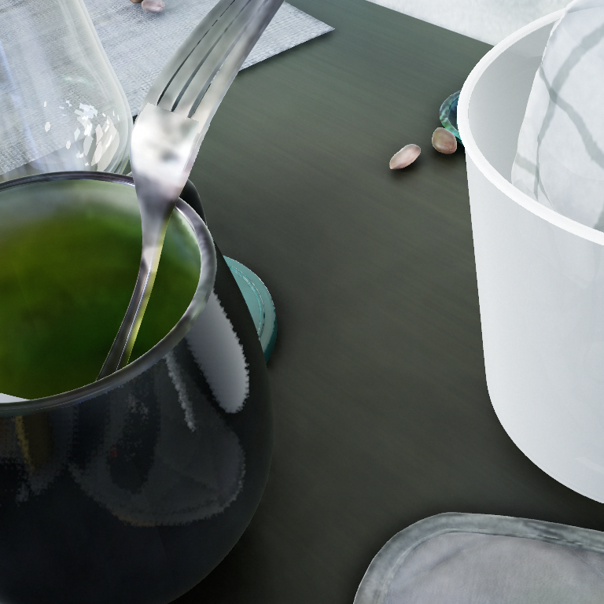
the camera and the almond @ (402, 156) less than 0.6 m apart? Yes.
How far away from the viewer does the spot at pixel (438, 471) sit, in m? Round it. 0.31 m.
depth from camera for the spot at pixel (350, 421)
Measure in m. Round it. Its depth is about 0.33 m.
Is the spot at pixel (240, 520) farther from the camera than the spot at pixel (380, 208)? No.
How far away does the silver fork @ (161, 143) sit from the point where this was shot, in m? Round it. 0.24 m from the camera.
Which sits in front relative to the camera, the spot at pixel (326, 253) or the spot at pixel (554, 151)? The spot at pixel (554, 151) is closer to the camera.
